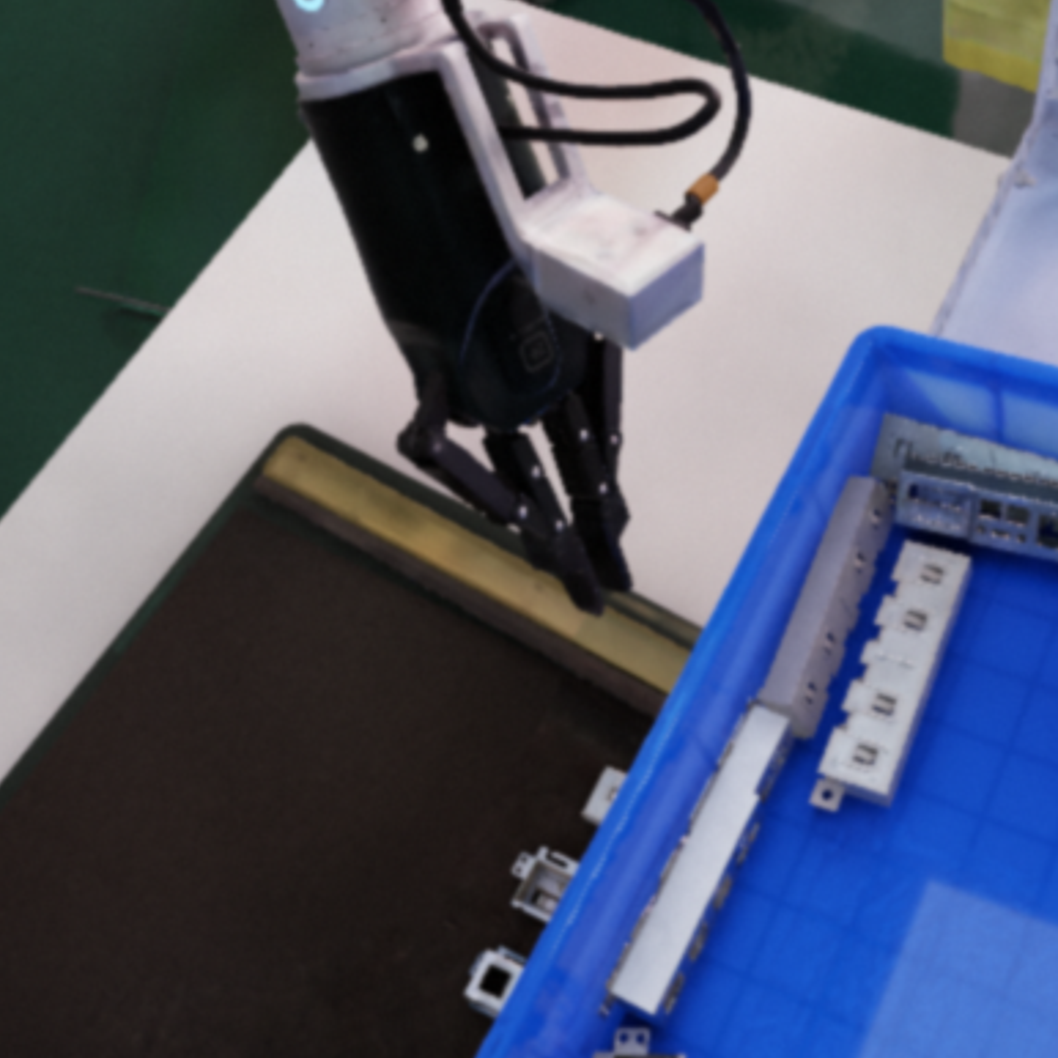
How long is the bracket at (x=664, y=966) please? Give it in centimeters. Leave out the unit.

12.7

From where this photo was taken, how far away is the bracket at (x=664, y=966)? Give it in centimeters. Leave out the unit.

57.7

